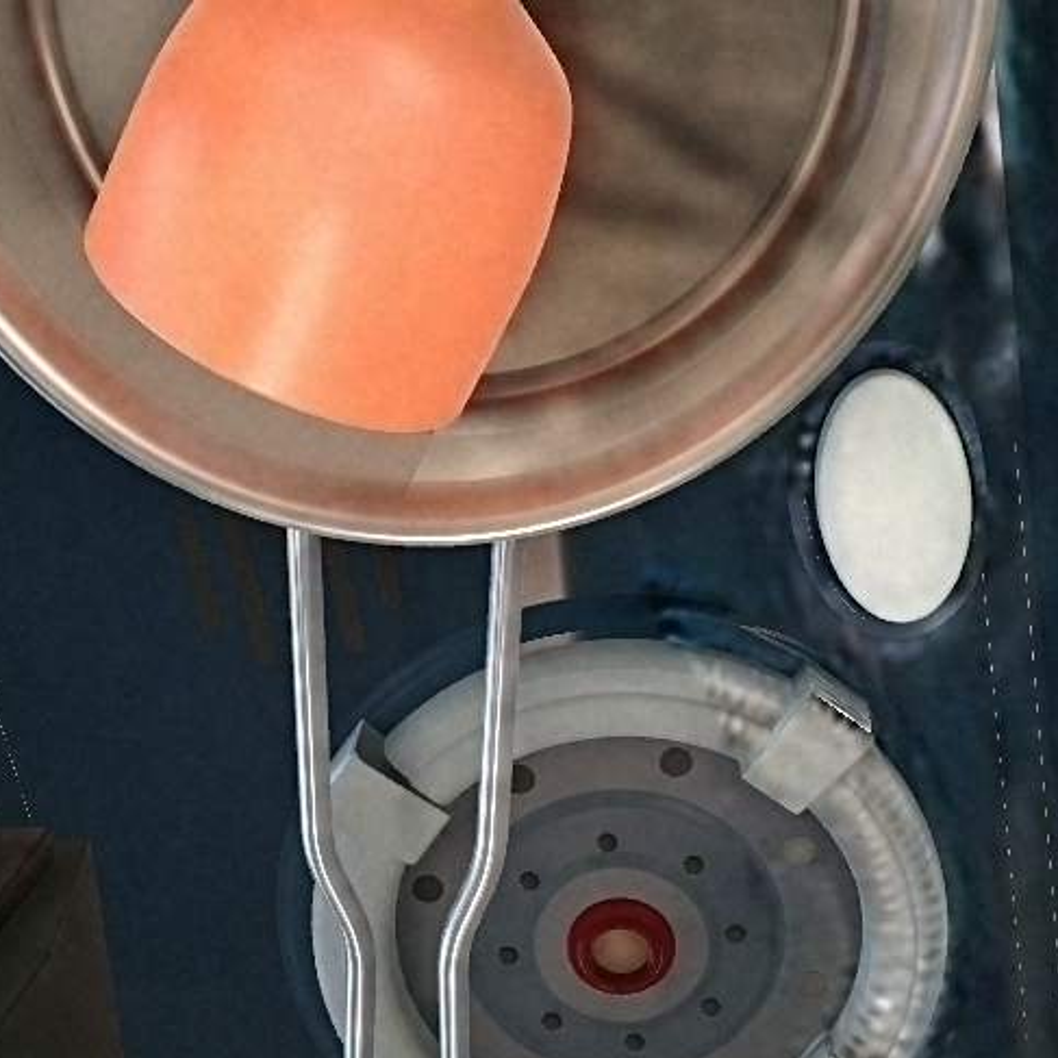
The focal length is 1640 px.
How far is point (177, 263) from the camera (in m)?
0.13
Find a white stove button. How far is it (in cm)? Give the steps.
Location: (900, 511)
Edges: (892, 369), (892, 620)
Span in pixels = 620 - 369 = 251 px
Physical span ~ 2.9 cm
Distance from the camera = focal length * physical span / span in pixels = 1640 * 2.9 / 251 = 18.9 cm
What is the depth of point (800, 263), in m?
0.16
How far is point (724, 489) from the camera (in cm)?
19.1
